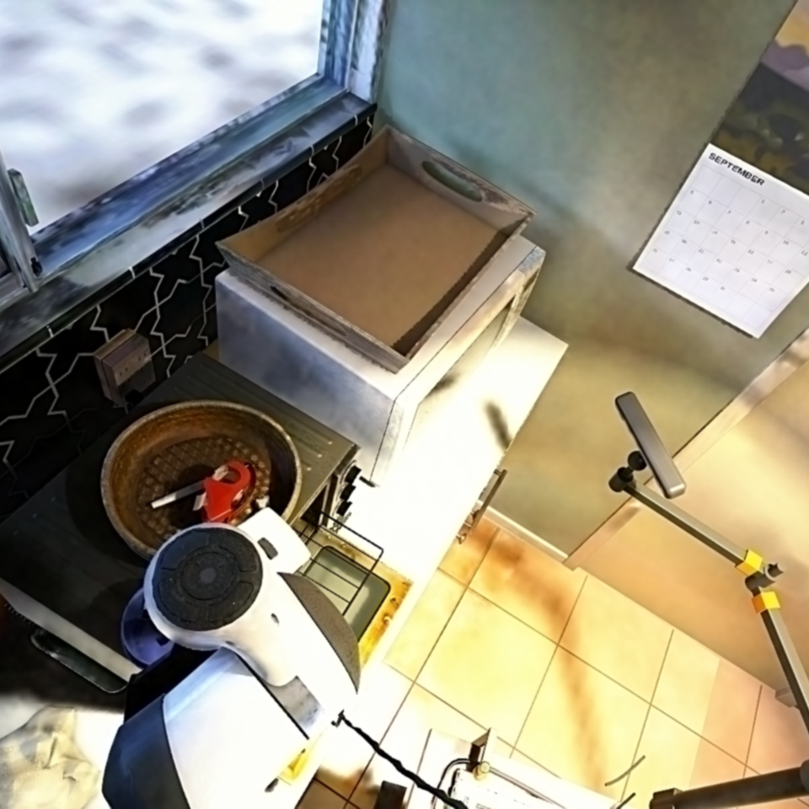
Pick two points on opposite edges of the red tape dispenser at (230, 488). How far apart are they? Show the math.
Actual span ≈ 9.0 cm
Opposite edges: (202, 515), (253, 468)
Span in the image = √((253 - 202)² + (515 - 468)²) = 69 px
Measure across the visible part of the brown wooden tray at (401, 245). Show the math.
Actual span ≈ 34.8 cm
Opposite edges: (318, 185), (457, 304)
Span in the image = √((457 - 318)² + (304 - 185)²) = 183 px
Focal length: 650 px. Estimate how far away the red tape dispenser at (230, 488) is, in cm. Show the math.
Depth = focal length · actual span / span in the image = 650 · 9.0 / 69 = 84.8 cm
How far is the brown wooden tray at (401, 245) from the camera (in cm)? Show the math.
Depth = focal length · actual span / span in the image = 650 · 34.8 / 183 = 123.6 cm
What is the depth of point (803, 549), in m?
1.77
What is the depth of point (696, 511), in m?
1.87
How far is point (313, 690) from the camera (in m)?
0.45
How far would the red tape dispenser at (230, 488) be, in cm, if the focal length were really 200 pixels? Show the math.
Depth = focal length · actual span / span in the image = 200 · 9.0 / 69 = 26.1 cm
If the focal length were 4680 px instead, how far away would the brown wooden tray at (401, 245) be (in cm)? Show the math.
Depth = focal length · actual span / span in the image = 4680 · 34.8 / 183 = 890.0 cm
